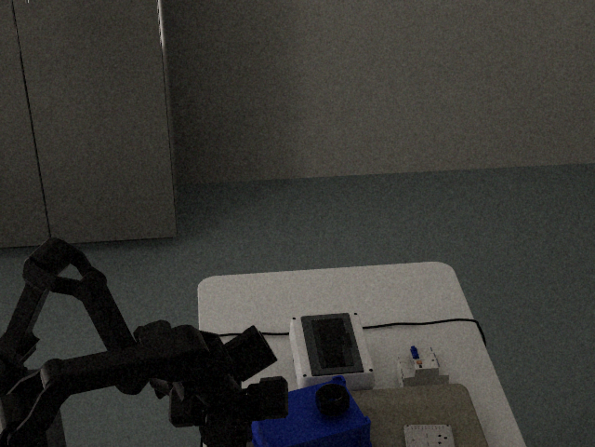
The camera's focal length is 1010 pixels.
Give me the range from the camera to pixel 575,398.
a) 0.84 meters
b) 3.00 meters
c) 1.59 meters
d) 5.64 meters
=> b)
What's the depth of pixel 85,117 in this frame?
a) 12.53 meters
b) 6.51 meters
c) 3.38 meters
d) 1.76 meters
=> c)
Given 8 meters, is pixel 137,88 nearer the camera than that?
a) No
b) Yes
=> b)
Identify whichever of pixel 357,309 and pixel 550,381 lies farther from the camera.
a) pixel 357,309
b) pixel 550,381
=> b)
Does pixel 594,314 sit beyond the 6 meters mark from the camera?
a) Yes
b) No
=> b)
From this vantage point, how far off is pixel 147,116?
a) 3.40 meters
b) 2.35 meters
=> a)
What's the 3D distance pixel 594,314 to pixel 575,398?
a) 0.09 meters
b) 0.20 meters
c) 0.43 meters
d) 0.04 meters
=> c)
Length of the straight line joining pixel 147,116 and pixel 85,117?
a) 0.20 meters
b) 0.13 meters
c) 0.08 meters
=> a)
